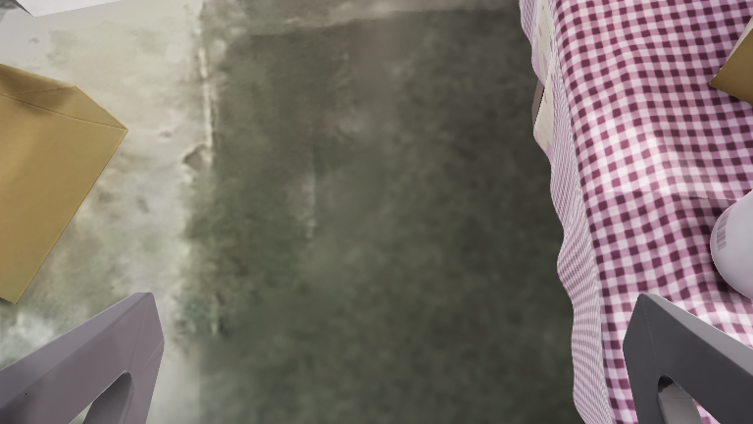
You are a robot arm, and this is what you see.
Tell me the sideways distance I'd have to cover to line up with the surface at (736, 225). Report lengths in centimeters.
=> 14.6 cm to the right.
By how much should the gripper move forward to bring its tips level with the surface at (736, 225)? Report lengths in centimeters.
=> 12.9 cm.
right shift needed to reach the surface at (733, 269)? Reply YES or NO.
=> YES.
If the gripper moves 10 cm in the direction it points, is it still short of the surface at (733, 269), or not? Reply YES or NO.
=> YES.
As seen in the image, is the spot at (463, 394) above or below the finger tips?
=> Below.
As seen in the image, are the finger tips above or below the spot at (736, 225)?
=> Below.
